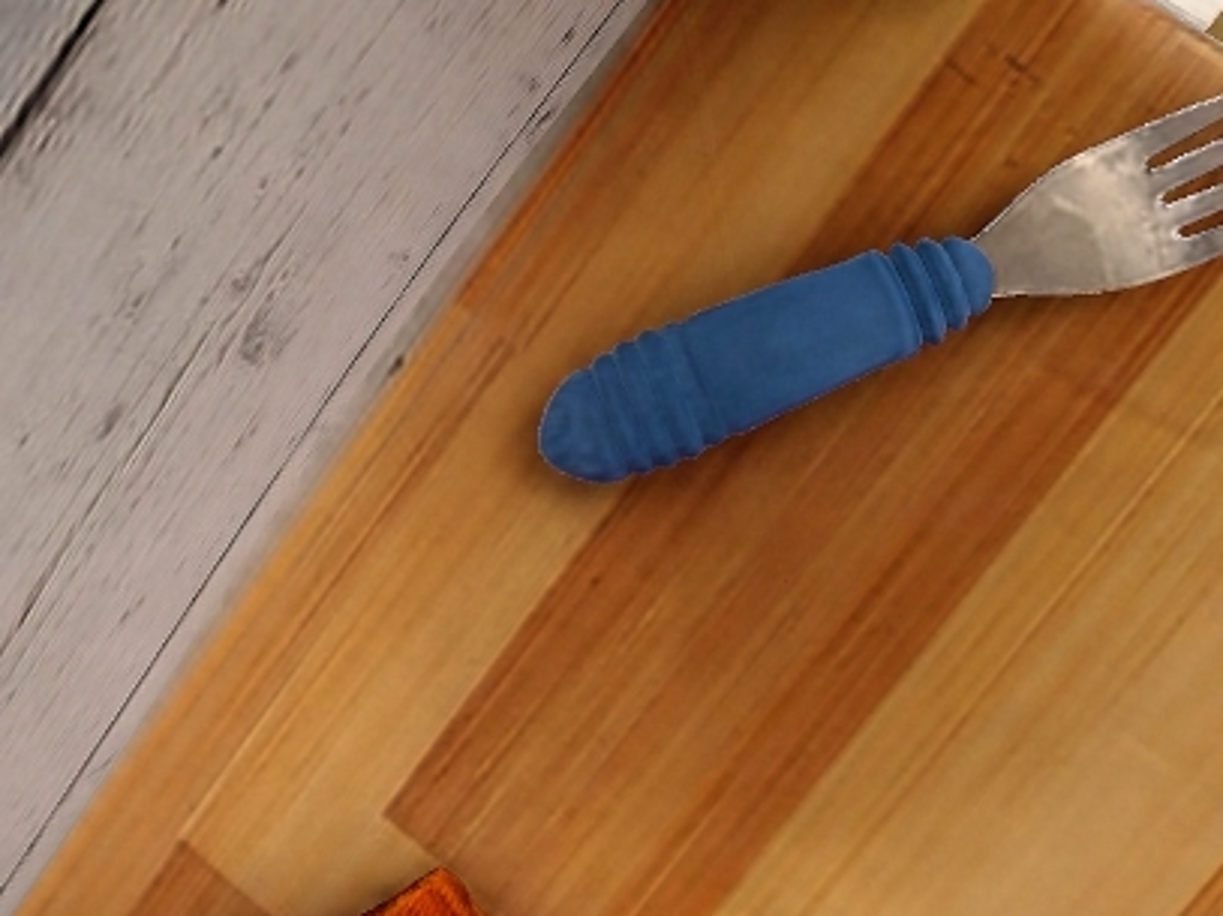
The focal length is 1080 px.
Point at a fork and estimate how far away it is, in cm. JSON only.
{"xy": [644, 391], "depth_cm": 18.9}
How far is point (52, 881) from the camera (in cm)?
22.4
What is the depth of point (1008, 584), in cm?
19.1
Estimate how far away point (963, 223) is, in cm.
19.3
